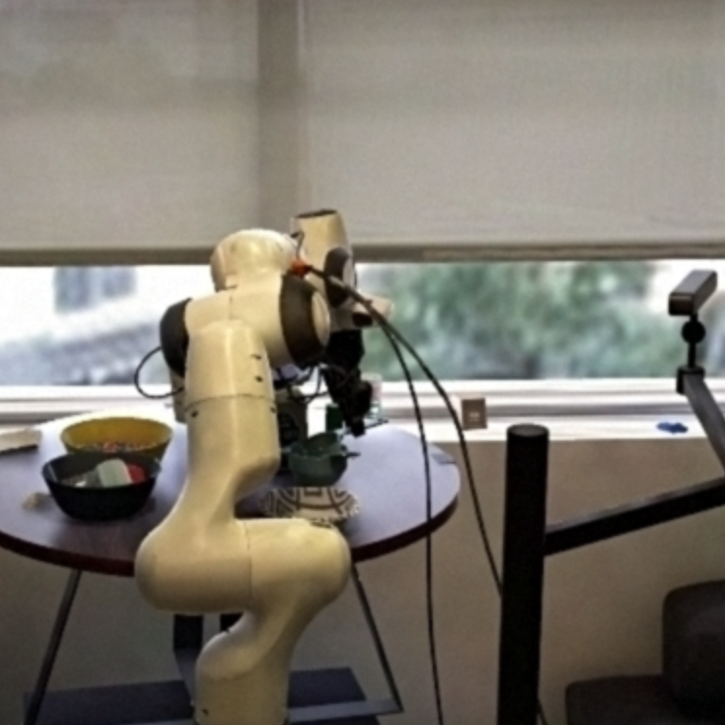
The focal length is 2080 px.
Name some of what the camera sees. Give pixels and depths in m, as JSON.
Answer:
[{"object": "dark bowl", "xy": [90, 497], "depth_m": 2.965}, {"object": "yellow bowl", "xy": [69, 437], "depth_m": 3.226}]

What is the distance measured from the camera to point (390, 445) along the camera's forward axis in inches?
132.90

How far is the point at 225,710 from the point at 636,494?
70.10 inches

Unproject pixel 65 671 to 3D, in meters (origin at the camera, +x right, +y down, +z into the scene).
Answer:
(-0.587, 0.611, 4.109)

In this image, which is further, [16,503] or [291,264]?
[16,503]

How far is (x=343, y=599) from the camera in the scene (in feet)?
13.484

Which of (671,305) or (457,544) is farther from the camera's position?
(457,544)

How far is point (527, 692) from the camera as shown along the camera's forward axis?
7.212ft

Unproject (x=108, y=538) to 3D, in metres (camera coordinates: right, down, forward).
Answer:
(-0.360, 0.250, 2.942)

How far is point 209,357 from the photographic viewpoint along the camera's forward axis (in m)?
2.492

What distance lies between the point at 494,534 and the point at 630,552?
0.278 meters

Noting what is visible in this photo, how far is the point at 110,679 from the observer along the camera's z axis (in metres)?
4.120

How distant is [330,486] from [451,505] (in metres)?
0.194

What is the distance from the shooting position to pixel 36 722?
10.975ft

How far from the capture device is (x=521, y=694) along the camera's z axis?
86.50 inches

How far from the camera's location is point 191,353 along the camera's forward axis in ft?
8.248

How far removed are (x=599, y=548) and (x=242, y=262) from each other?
167.2cm

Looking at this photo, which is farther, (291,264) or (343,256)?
(343,256)
